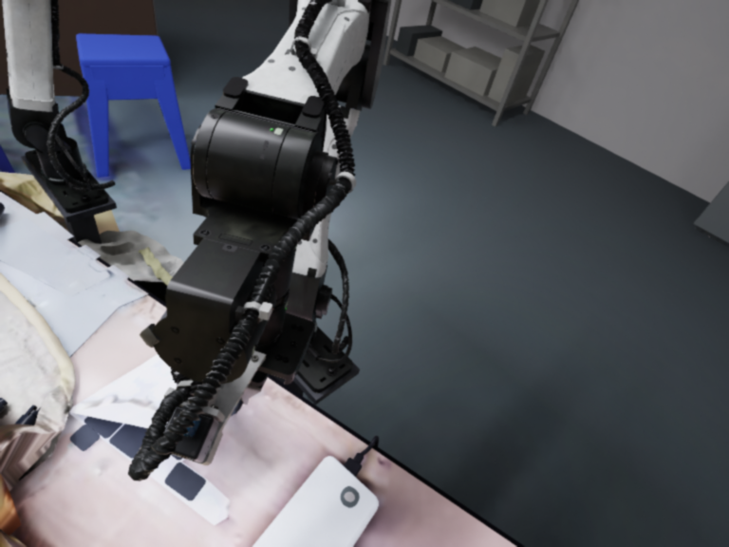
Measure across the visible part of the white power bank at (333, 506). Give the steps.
Real size ~ 8.1 cm
Endpoints: (304, 482), (363, 530)
Size in pixels = sqrt((363 - 304)**2 + (530 - 482)**2) = 76 px
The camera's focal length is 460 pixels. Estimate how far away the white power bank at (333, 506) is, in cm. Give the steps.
Depth = focal length * real size / size in pixels = 460 * 8.1 / 76 = 49.0 cm
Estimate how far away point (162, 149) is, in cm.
210.9
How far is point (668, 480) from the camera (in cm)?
135.8
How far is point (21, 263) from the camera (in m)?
0.675
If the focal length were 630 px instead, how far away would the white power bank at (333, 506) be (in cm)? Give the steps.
Depth = focal length * real size / size in pixels = 630 * 8.1 / 76 = 67.1 cm
